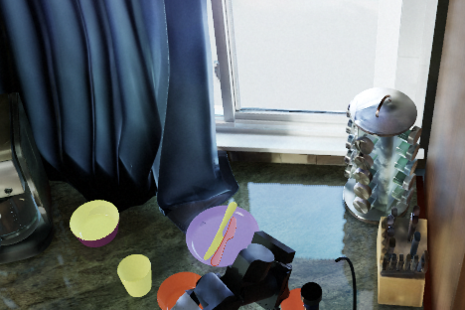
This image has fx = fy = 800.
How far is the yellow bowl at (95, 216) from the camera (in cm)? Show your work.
Actual span ~ 9.8 cm
Edges: (88, 202), (100, 238)
Apparent span = sqrt((100 - 88)**2 + (238 - 202)**2) = 38 px
Depth = focal length * actual span / apparent span = 800 * 9.8 / 38 = 206.3 cm
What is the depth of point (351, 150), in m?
2.08
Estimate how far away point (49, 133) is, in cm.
207.7
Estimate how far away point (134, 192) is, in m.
2.13
